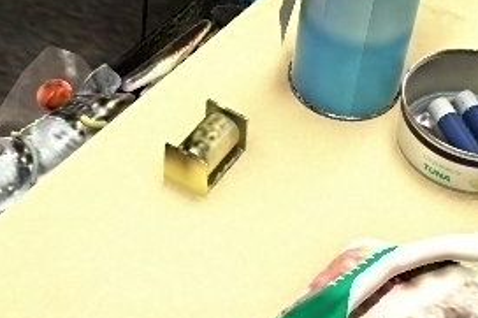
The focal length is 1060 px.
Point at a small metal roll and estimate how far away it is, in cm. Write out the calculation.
Location: (194, 173)
Endpoints: (175, 182), (235, 112)
Apparent span = √((235 − 175)² + (182 − 112)²) = 92 px
Physical span ≈ 4.9 cm
Distance = focal length × physical span / apparent span = 1060 × 4.9 / 92 = 56.5 cm
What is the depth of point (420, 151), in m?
0.581
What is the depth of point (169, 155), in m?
0.548
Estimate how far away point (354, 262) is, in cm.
51.3
